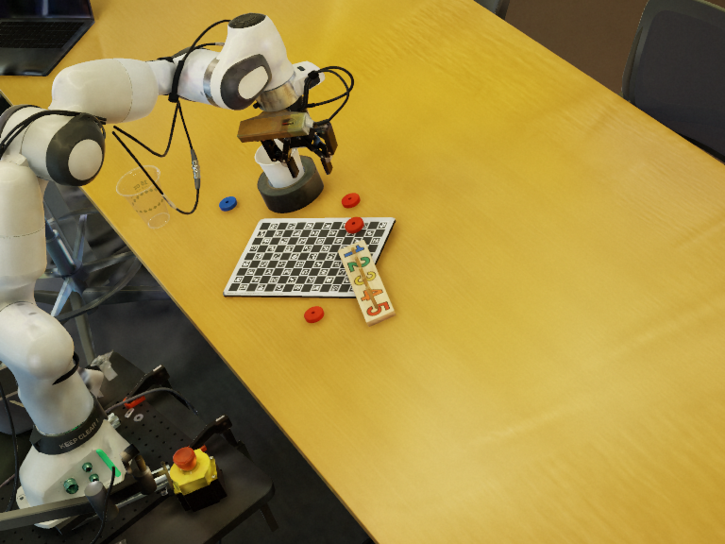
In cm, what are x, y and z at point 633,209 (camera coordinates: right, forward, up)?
(48.3, 345.0, 11.2)

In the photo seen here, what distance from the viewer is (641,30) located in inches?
144.48

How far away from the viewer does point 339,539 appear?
4.521 m

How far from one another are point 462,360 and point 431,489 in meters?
0.295

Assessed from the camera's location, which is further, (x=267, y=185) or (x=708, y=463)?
(x=267, y=185)

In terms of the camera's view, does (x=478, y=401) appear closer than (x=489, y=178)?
Yes

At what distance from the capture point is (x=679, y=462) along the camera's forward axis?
2.950m

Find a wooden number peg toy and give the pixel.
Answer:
(361, 272)

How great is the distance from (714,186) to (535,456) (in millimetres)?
668

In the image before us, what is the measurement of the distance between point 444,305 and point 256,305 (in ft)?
1.278

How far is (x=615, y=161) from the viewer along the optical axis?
140.65 inches

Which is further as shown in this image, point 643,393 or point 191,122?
point 191,122

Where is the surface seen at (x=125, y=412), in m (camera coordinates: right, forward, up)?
(-0.445, 3.630, -0.263)

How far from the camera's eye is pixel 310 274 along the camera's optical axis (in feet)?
11.839

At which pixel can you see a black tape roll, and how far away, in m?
[280,202], 3.789 m

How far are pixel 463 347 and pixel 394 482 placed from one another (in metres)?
0.312

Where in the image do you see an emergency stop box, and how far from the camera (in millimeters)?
(200, 473), 3341 millimeters

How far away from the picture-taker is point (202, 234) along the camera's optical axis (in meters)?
3.847

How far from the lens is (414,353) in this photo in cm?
335.2

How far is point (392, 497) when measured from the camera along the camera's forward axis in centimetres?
310.2
